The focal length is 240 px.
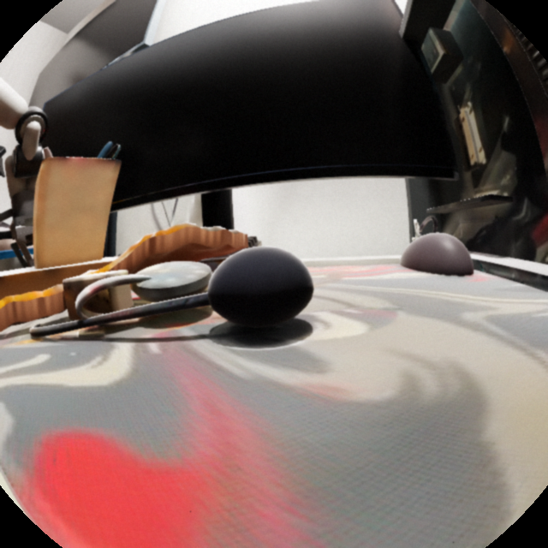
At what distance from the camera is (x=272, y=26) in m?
0.24

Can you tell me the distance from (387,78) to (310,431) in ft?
1.24

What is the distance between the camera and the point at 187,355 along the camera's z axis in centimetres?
7.3

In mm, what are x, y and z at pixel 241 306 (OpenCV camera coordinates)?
(-11, 11, 78)

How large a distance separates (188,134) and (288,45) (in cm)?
21.4

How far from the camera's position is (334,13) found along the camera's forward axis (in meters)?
0.21

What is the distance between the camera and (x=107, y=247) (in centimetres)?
49.6

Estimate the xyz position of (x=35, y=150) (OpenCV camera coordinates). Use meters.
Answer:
(-0.370, -0.192, 0.199)

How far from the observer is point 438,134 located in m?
0.22

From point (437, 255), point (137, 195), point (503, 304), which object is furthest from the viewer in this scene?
point (137, 195)

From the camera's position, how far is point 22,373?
0.04 metres

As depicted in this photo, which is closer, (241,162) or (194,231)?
(194,231)

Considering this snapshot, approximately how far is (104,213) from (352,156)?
0.29m

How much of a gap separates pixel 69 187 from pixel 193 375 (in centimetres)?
22.4

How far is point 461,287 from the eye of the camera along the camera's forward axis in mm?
125

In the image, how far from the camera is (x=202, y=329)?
9.8cm

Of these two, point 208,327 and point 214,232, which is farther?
point 214,232
